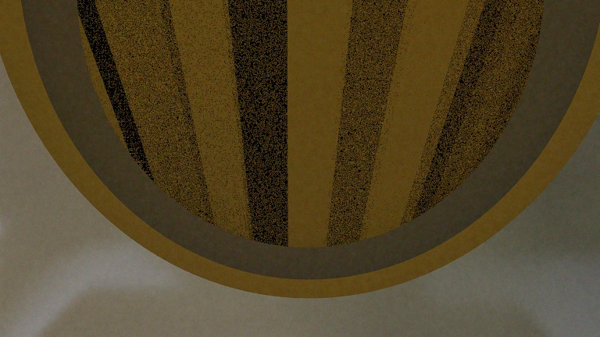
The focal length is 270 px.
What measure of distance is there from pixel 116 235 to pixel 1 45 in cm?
1.0

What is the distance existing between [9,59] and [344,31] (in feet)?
0.071

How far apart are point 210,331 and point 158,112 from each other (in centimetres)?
2.0

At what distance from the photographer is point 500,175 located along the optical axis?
0.050ft

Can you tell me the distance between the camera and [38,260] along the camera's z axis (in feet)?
0.051

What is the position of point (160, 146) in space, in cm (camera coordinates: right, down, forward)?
(-1.4, -0.2, 2.8)

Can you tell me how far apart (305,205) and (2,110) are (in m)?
0.023

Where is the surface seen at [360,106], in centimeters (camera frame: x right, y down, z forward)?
(0.6, -0.6, 2.6)

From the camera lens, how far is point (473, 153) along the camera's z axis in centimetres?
2.7

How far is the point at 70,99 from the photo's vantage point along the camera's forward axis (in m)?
0.014

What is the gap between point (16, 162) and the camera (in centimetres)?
1.3

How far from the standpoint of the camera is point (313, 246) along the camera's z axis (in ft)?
0.104

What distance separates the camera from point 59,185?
14 mm

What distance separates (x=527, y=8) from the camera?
23mm

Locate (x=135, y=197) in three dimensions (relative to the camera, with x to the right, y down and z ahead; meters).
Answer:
(-0.010, 0.002, 0.016)

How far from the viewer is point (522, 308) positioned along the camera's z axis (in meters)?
0.016
